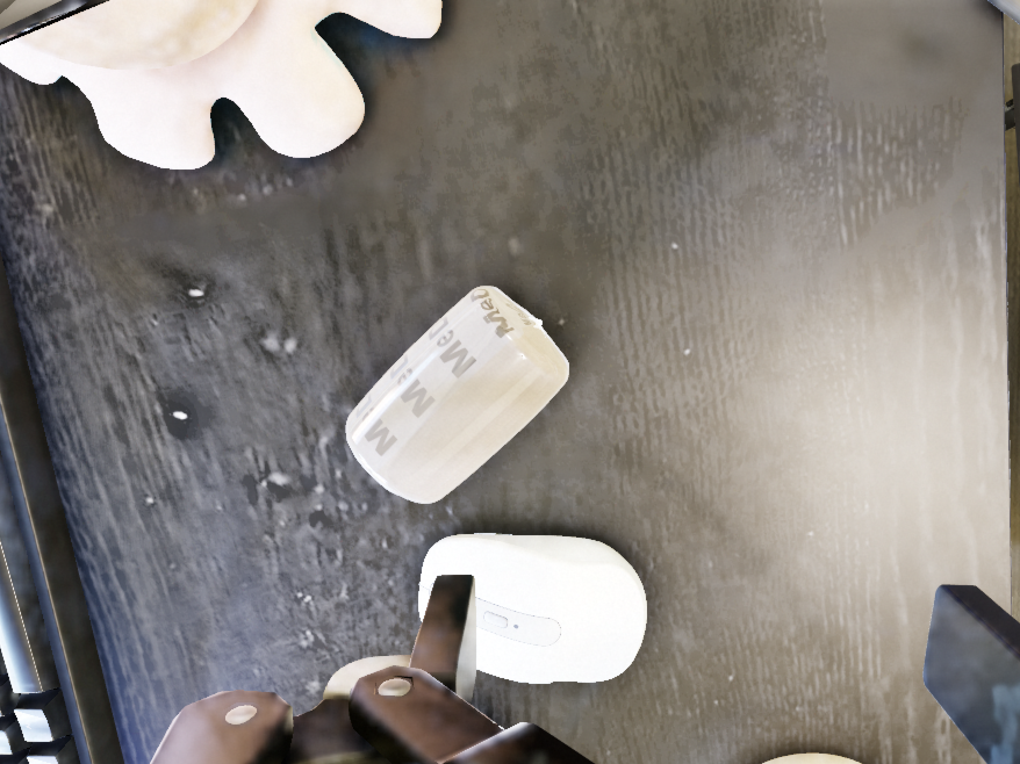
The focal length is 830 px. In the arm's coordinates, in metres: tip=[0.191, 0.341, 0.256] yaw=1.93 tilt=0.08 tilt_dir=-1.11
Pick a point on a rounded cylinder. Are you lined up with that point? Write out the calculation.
Rounded cylinder: pixel (486, 357)
Going straight down, the gripper lands at: (650, 401)
Error right in the picture ≈ -0.061 m
Error up in the picture ≈ 0.024 m
Picture right, in the arm's axes = (cos(yaw), sin(yaw)) = (cos(1.93), sin(1.93)) = (-0.352, 0.936)
Picture up, in the arm's axes = (-sin(yaw), cos(yaw)) = (-0.936, -0.352)
Move = error right · picture right + error up · picture up = -0.061 · (-0.352, 0.936) + 0.024 · (-0.936, -0.352) = (-0.001, -0.066) m
Goal = tip + move = (0.191, 0.341) + (-0.001, -0.066) = (0.190, 0.275) m
Length of the move = √((-0.001)² + (-0.066)²) = 0.066 m
Lined up (within 0.02 m)? 0.066 ≥ 0.02, so no
